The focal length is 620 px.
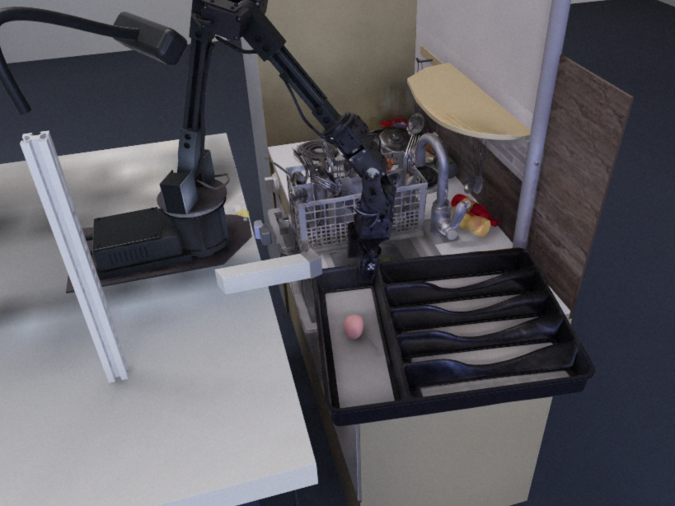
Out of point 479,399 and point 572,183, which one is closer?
point 479,399

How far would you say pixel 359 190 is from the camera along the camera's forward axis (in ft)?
3.862

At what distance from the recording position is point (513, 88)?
3.466 ft

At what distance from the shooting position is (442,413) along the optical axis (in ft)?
3.517

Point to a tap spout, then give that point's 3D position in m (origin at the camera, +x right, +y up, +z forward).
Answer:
[442, 171], at (0.191, 0.147, 1.121)

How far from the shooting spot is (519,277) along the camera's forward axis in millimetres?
1037

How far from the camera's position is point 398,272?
1.073 meters

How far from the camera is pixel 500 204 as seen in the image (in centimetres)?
118.5

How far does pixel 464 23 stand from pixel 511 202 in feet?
1.188

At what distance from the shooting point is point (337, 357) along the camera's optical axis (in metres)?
0.943

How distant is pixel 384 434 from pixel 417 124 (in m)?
0.739

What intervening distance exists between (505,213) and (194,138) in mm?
609

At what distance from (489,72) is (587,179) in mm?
332

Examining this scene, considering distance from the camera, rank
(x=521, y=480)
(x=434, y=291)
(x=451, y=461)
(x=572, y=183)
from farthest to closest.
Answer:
1. (x=521, y=480)
2. (x=451, y=461)
3. (x=434, y=291)
4. (x=572, y=183)

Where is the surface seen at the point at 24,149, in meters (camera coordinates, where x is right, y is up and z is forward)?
(-0.282, 0.093, 0.572)

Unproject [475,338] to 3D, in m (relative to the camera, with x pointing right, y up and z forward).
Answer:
(0.209, -0.130, 0.944)

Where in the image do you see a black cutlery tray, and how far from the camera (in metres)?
[425, 342], 0.930 metres

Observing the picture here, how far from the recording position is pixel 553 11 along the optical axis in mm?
873

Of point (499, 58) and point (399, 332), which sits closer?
point (399, 332)
